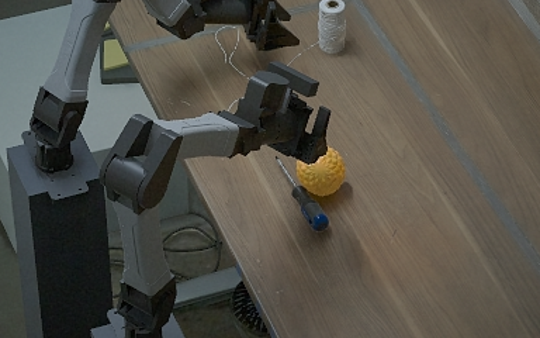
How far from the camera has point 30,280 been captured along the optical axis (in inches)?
184.86

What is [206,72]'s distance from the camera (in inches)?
186.51

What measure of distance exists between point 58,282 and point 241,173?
1.348 ft

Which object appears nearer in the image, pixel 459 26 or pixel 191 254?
pixel 459 26

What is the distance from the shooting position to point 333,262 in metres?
4.342

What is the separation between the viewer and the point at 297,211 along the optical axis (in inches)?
174.83

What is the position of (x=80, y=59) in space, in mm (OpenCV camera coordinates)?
(-332, -191, 4432)

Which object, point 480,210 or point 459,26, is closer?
point 480,210

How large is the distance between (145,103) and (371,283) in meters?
1.457

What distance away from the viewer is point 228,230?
4407 mm

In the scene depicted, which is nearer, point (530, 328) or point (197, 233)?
point (530, 328)

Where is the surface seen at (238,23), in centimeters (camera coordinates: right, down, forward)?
(-5.8, -26.9, 467.1)

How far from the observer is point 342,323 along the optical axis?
4230mm

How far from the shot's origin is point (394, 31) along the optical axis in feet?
15.821

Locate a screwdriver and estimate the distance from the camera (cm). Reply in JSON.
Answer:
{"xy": [314, 217], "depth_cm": 438.1}

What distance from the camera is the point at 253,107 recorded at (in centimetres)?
415.1

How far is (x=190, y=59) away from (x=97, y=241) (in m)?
0.405

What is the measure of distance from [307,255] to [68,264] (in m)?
0.510

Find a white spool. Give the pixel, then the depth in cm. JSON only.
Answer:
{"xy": [335, 21], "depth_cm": 472.2}
